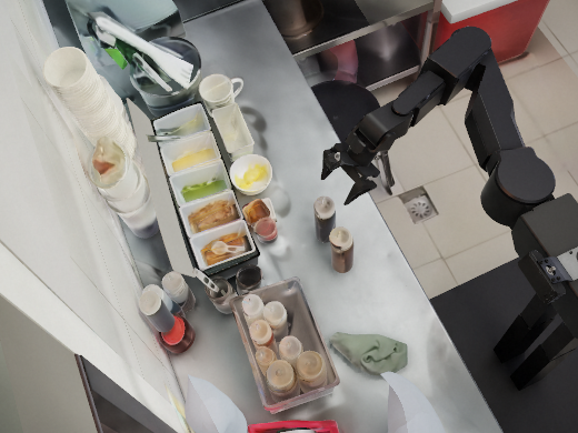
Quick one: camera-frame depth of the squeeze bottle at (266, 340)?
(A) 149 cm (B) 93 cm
(A)
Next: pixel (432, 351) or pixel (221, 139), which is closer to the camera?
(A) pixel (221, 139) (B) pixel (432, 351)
(B)
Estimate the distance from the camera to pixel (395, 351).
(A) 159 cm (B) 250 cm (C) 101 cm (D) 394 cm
(A)
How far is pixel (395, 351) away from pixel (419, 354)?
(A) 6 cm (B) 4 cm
(A)
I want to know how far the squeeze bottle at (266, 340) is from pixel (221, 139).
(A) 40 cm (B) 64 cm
(B)
